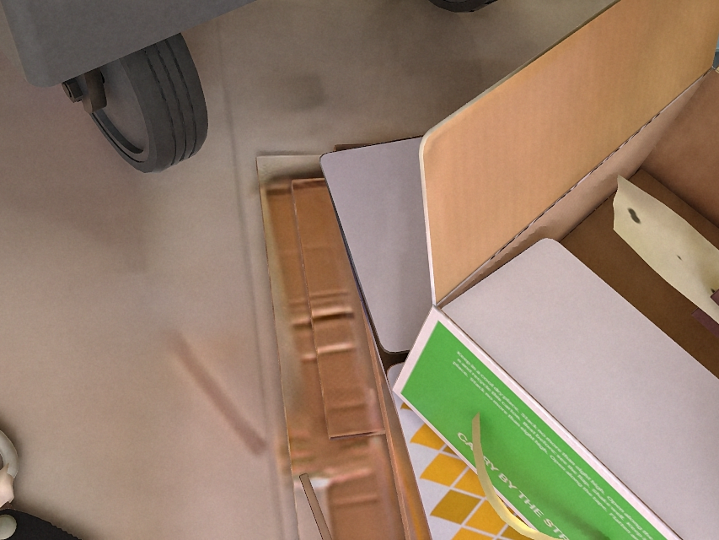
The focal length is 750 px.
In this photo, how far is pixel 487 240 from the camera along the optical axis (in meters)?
0.405

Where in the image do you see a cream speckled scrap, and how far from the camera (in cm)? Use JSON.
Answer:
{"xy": [660, 228], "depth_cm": 48.3}

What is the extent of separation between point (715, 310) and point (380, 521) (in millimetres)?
252

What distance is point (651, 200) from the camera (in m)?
0.509

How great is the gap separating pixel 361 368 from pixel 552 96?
0.827 ft

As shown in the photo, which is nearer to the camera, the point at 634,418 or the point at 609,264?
the point at 634,418

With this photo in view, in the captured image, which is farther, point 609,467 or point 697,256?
point 697,256

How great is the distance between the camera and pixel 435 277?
38.3 centimetres

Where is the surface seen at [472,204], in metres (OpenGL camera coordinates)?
(0.057, 0.033, -0.377)

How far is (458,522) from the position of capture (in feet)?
1.520

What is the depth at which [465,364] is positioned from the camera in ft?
1.326

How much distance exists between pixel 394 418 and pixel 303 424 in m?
0.067

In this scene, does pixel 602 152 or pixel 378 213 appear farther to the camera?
pixel 378 213

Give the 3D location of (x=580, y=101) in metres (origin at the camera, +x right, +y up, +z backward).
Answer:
(0.121, 0.092, -0.409)

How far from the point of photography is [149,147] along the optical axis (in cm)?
55.0

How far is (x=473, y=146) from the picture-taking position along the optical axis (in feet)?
1.165

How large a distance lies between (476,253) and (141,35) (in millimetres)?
229

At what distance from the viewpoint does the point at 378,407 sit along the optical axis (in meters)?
0.538
